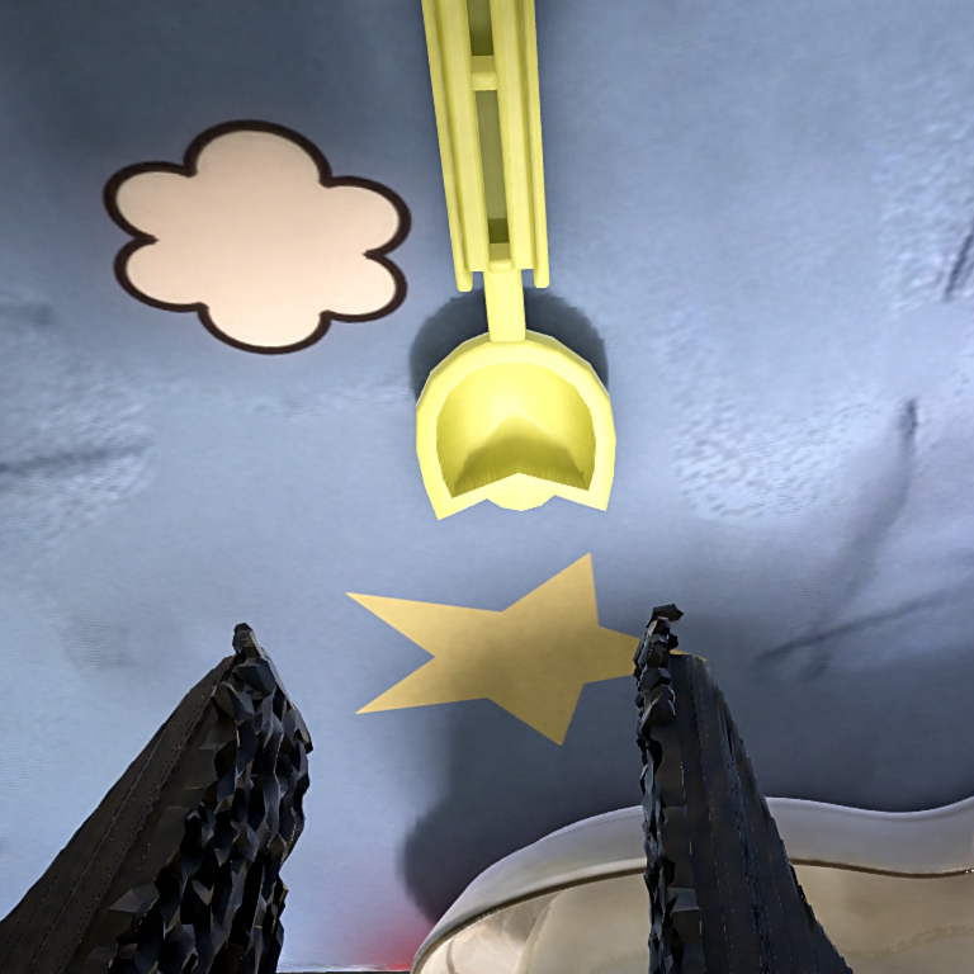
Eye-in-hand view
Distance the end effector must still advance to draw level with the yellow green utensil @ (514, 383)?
About 0.057 meters.

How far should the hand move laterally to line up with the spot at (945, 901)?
Right 0.070 meters.

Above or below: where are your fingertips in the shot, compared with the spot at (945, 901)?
Above.

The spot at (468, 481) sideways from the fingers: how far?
Left 0.007 meters.

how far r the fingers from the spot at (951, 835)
About 0.167 meters.

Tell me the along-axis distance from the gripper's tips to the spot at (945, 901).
About 0.057 meters.

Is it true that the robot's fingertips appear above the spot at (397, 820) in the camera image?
Yes.

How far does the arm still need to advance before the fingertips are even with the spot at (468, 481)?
About 0.054 meters.

